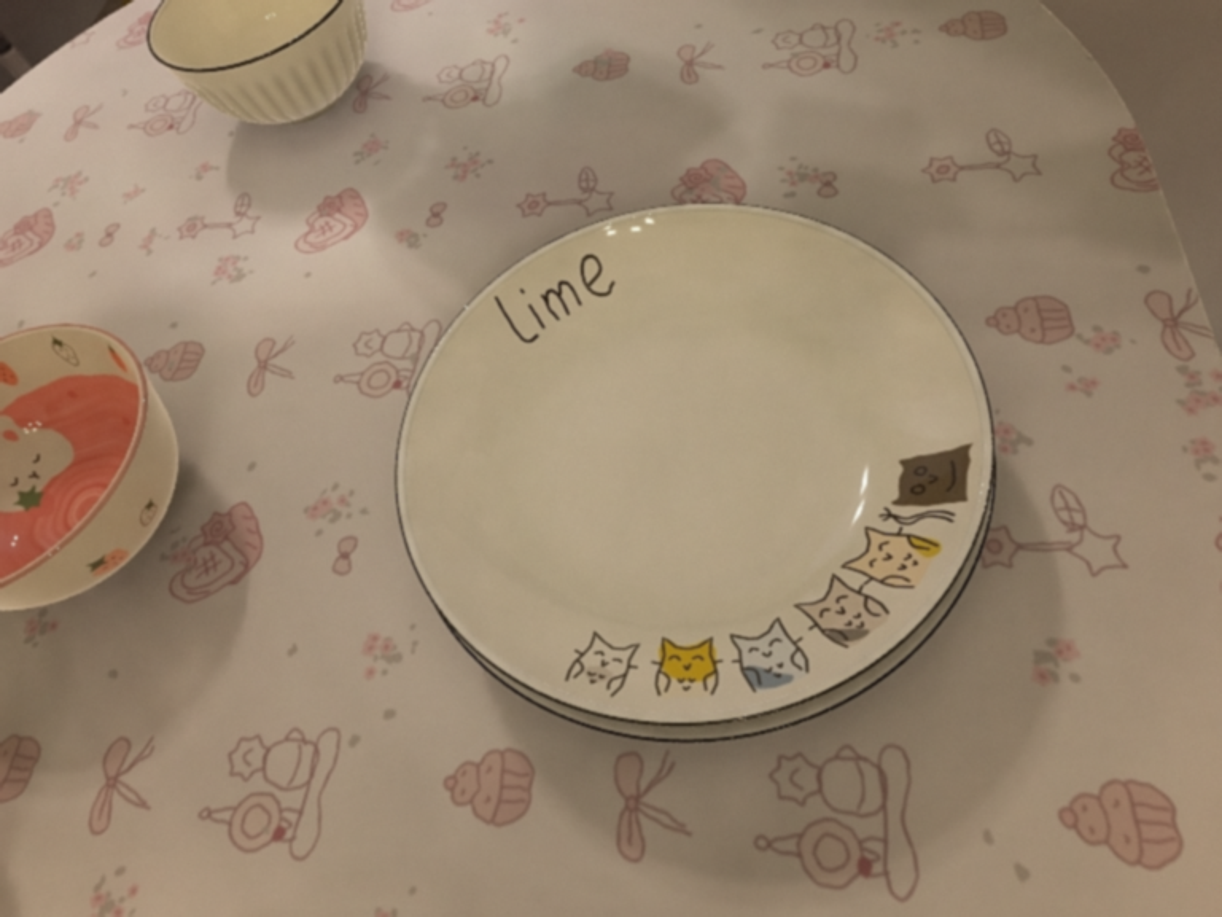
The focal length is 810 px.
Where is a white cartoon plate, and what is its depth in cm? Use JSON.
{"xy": [595, 489], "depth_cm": 30.1}
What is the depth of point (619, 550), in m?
0.288
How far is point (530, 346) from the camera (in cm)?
32.7
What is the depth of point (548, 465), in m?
0.309
